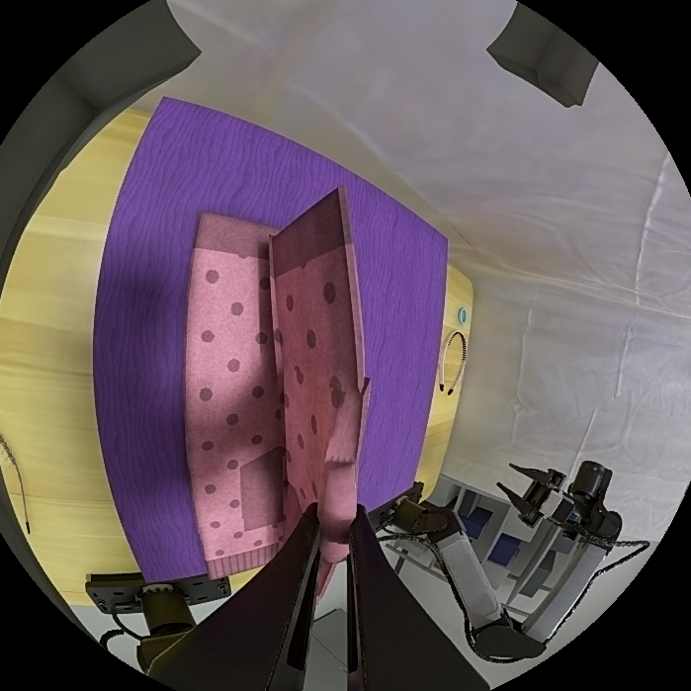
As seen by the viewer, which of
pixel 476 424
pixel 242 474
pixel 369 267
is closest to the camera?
pixel 242 474

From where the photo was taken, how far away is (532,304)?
0.519 m

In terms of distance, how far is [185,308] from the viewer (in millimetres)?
133

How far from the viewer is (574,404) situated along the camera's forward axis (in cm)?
42.4

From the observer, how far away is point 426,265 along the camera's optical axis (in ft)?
0.977

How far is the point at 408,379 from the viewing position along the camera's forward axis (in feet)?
0.974

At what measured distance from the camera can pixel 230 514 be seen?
6.26 inches

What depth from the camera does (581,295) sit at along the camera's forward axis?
1.265ft

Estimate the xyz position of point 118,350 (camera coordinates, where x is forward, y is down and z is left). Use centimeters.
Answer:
(10.8, 0.4, 12.4)

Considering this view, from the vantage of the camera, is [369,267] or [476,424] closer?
[369,267]

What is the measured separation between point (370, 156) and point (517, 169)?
13.7 cm

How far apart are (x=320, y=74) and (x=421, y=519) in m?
0.600

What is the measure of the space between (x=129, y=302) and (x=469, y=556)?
55.7cm

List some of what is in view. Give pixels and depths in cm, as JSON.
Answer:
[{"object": "purple rectangular mat", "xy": [131, 391], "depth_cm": 11.5}, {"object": "short trousers", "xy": [278, 414], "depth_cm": 18.0}]

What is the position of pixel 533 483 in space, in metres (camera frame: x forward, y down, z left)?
(0.343, 0.245, -0.334)

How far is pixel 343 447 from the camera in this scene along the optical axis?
0.087 meters

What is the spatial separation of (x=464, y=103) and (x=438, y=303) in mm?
245

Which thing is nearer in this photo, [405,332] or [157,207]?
[157,207]
